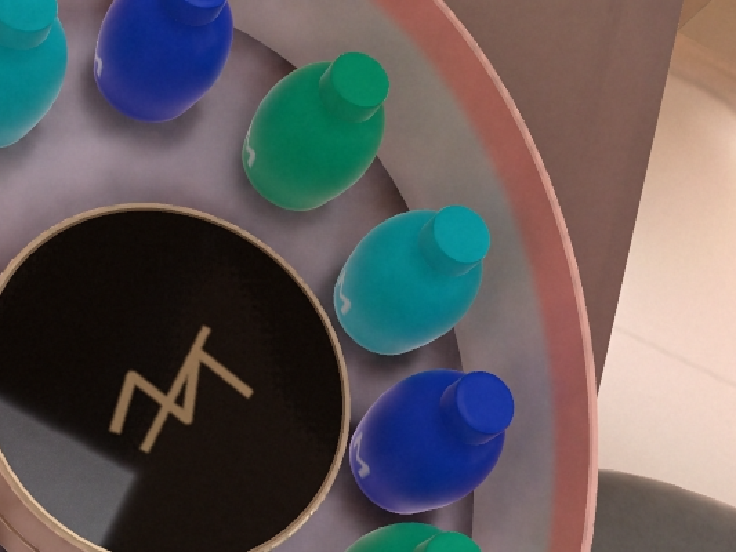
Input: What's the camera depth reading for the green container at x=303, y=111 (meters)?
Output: 0.347 meters
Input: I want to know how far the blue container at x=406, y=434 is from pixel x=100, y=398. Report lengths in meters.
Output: 0.062 meters
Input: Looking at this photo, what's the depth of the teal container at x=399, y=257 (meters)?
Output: 0.342 meters
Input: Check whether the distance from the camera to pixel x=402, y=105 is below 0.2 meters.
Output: Nope
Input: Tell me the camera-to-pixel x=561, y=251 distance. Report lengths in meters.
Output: 0.338 meters
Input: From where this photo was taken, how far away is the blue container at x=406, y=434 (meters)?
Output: 0.330 meters
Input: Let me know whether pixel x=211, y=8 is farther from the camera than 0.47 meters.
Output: Nope
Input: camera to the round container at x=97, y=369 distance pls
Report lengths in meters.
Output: 0.310 meters
